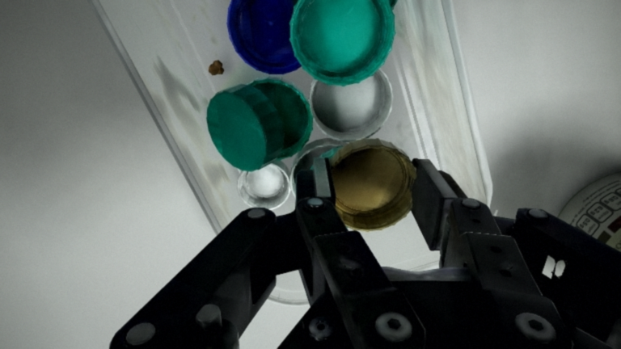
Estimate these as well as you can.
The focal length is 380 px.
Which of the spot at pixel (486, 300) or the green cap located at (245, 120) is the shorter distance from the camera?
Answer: Looks like the spot at pixel (486, 300).
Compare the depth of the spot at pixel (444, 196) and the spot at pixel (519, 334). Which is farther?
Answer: Farther: the spot at pixel (444, 196)
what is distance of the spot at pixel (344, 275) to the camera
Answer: About 3.3 in from the camera.
